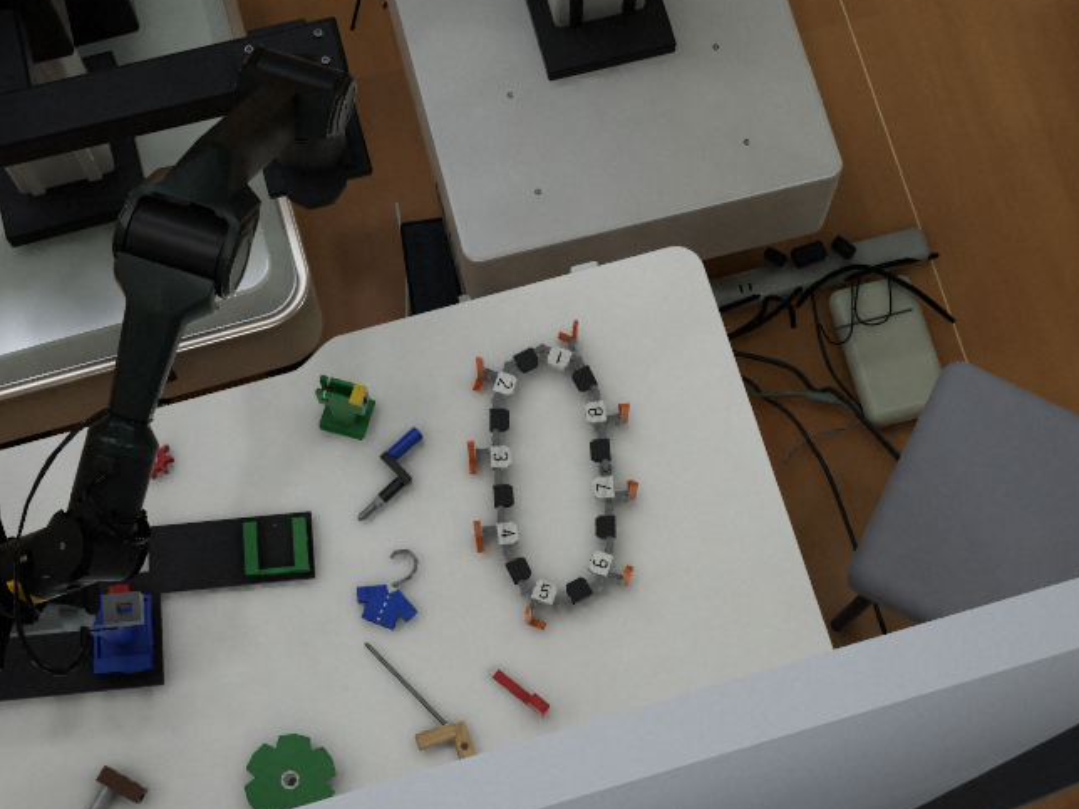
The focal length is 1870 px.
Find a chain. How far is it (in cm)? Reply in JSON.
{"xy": [523, 573], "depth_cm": 185.2}
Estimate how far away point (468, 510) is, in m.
1.898
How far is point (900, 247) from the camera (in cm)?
275.5
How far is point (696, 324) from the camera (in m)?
1.962
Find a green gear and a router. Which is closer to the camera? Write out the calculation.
Green gear: at (290, 756), depth ≈ 179.2 cm
Router: at (883, 382), depth ≈ 267.8 cm
Depths: 179.2 < 267.8
Answer: green gear
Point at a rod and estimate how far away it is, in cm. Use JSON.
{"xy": [423, 739], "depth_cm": 181.0}
